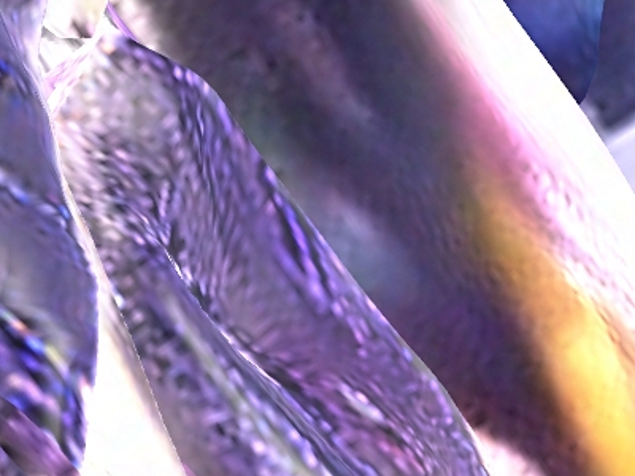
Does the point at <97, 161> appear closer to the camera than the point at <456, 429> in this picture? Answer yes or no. yes
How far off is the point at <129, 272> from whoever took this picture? 747 mm
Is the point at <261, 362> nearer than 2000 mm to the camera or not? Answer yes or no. yes
